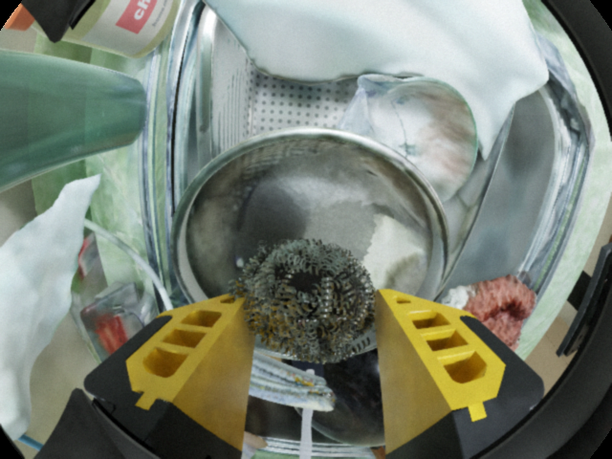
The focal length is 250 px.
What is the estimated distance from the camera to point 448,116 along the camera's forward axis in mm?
146

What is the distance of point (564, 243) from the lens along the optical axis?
0.167m

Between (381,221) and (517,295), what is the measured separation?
0.179m

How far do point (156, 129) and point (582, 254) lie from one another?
1.573 feet

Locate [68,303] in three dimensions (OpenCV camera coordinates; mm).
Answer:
(-140, 44, 96)

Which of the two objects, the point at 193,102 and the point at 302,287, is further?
the point at 193,102

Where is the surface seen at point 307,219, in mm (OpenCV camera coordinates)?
(1, -8, 204)

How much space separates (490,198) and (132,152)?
40.4 cm

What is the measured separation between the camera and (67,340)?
0.155 meters

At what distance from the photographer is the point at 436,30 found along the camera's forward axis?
110 millimetres

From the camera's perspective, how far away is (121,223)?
194mm

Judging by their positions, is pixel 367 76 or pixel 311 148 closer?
pixel 367 76

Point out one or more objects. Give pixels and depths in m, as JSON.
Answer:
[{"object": "thin hose", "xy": [149, 269], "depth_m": 0.169}, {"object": "grey steel wool scrubber", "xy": [297, 285], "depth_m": 0.078}]

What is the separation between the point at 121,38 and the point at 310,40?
12.3 cm

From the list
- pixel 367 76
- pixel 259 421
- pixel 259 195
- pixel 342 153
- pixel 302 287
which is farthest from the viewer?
pixel 259 421

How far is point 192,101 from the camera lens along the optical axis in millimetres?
176

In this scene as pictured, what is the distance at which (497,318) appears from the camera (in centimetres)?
20.9

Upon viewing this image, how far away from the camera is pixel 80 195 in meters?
0.086
